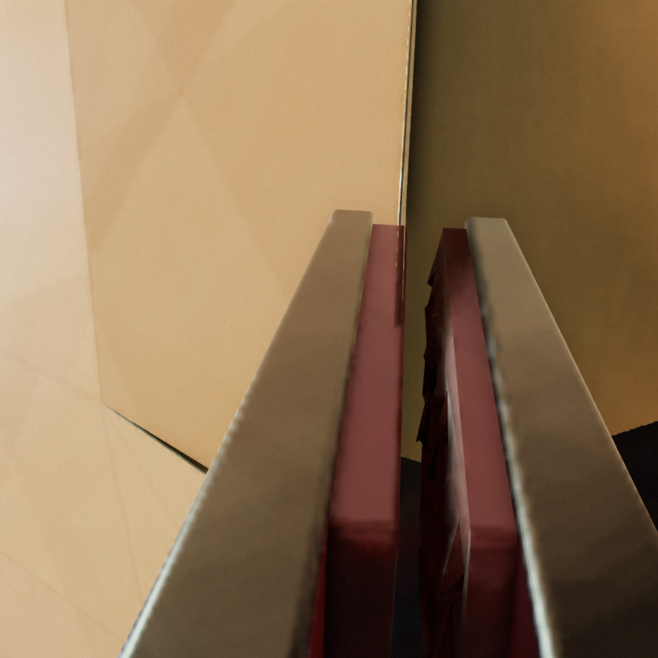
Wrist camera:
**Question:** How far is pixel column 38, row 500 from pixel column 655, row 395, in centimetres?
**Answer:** 16.1 centimeters.

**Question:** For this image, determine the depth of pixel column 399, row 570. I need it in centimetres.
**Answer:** 22.6 centimeters.

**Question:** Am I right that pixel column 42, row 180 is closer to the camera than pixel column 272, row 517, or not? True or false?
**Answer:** False.

